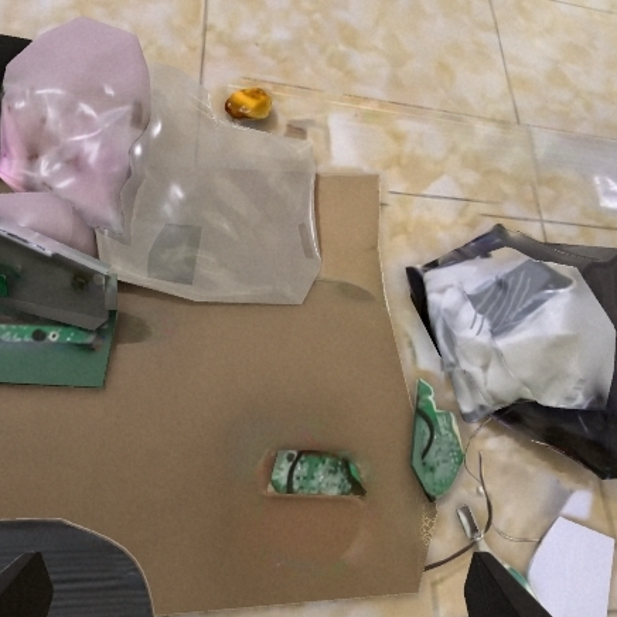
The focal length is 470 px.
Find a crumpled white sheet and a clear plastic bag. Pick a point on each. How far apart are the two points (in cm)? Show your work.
Crumpled white sheet: at (546, 310), depth ≈ 52.5 cm
Clear plastic bag: at (197, 220), depth ≈ 52.5 cm
Difference across the image ≈ 40.2 cm
Depth difference = 52.5 - 52.5 = 0.0 cm
Total distance = sqrt(difference across the image^2 + depth difference^2) = sqrt(40.2^2 + 0.0^2) = 40.2 cm
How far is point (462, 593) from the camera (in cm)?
48.0
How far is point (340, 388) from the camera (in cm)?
52.6
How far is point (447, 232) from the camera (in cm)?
63.7
